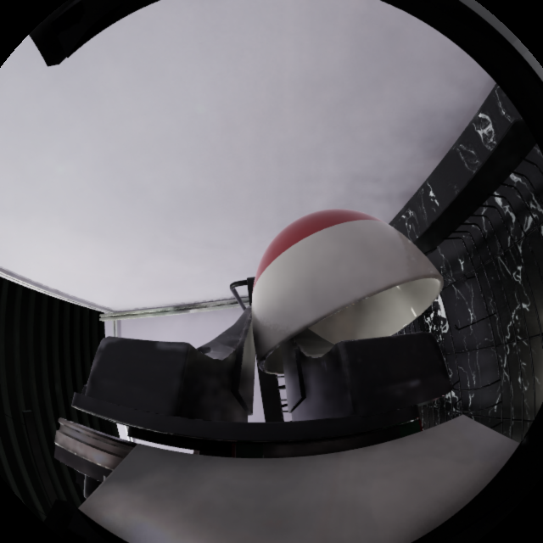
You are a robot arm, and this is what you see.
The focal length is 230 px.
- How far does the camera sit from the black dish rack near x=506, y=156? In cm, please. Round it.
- Around 9cm
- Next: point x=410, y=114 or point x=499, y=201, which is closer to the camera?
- Point x=499, y=201
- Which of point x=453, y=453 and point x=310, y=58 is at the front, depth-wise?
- Point x=453, y=453
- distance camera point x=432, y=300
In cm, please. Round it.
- Around 11cm
